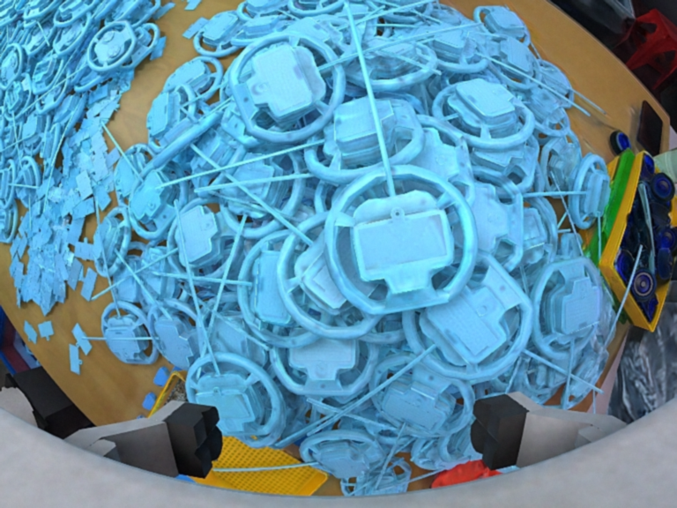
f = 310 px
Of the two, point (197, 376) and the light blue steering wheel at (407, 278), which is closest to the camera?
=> The light blue steering wheel at (407, 278).
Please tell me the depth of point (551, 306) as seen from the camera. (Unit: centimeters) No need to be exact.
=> 23 cm.
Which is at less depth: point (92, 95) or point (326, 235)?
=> Point (326, 235).
